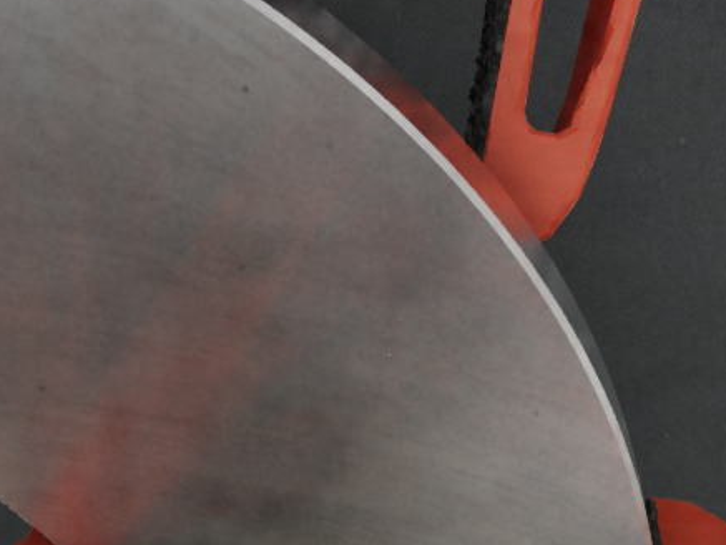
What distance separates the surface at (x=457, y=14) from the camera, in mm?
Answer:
roughly 313 mm
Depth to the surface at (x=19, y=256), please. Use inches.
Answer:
roughly 3.3 in
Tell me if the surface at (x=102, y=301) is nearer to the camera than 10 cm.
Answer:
yes
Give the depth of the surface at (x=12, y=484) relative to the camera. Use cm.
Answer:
roughly 9.2 cm
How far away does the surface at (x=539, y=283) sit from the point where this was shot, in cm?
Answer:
roughly 8.2 cm
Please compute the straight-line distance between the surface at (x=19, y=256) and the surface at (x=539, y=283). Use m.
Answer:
roughly 0.035 m
